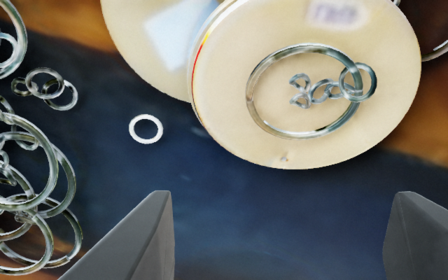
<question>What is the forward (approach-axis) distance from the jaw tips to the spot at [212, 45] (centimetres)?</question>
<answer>That'd be 3.6cm.</answer>
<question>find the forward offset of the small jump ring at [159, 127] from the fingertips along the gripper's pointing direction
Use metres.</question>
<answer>Approx. 0.044m.</answer>
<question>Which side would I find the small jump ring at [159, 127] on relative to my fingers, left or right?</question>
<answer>Left, as far as I can tell.</answer>
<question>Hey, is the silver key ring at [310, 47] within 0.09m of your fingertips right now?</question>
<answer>yes</answer>
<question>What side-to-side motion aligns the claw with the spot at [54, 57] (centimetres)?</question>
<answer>Around 4.9cm left.</answer>
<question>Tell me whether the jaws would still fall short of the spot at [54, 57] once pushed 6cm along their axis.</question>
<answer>no</answer>
